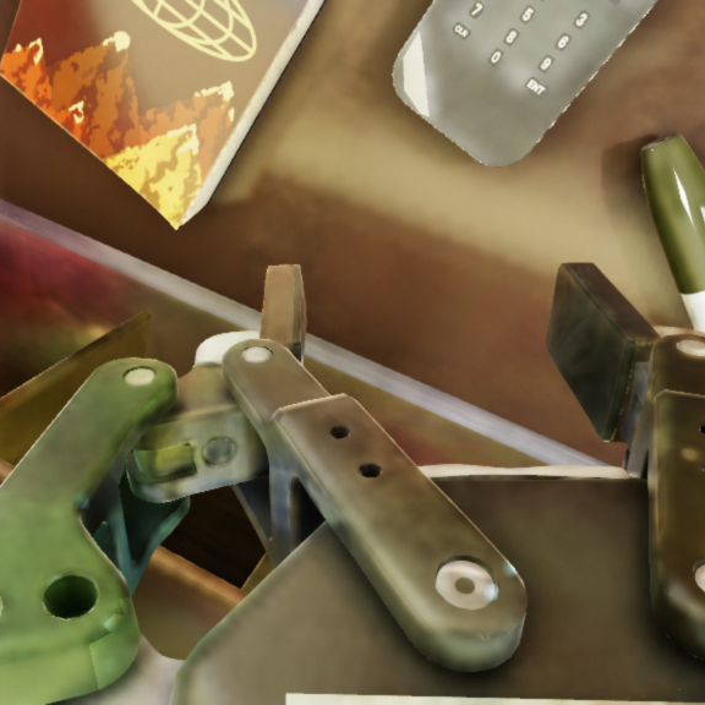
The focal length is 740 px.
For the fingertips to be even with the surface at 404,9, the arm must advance 5.6 inches.
